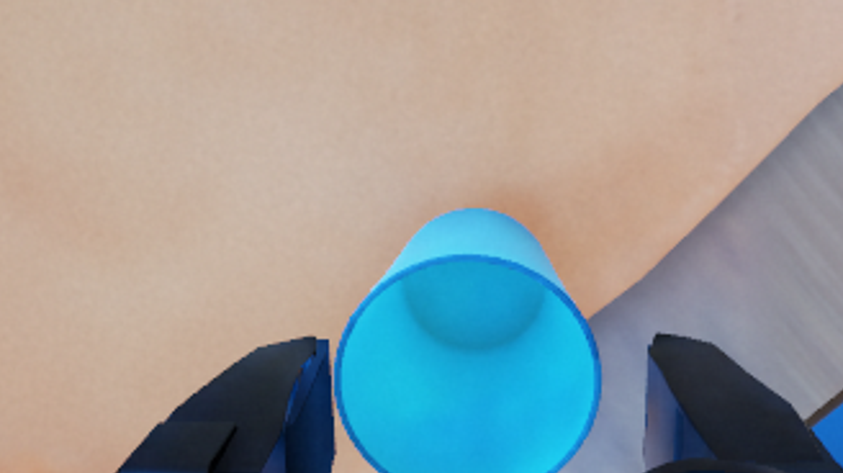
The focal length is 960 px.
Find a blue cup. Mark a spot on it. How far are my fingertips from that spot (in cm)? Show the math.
Where the fingertips would meet: pixel (488, 400), depth: about 16.3 cm
Blue cup: pixel (440, 374), depth: about 19.1 cm
Forward = object depth - fingertip depth = 19.1 - 16.3 = 2.8 cm
Right of the fingertips: about -1.0 cm
Down from the fingertips: about 0.1 cm
Total distance = sqrt(forward^2 + right^2 + down^2) = sqrt(2.8^2 + (-1.0)^2 + 0.1^2) = 3.0 cm
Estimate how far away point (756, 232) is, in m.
0.203
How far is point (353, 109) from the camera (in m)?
0.194
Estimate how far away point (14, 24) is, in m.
0.190
